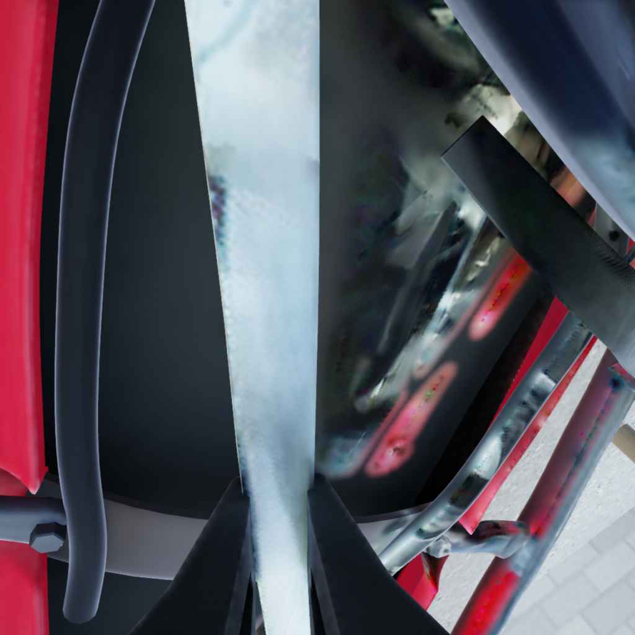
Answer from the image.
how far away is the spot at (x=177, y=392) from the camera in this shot 9.7 inches
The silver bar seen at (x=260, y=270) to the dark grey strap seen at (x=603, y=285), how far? 6.0 inches
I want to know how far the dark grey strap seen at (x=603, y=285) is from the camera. 7.5 inches
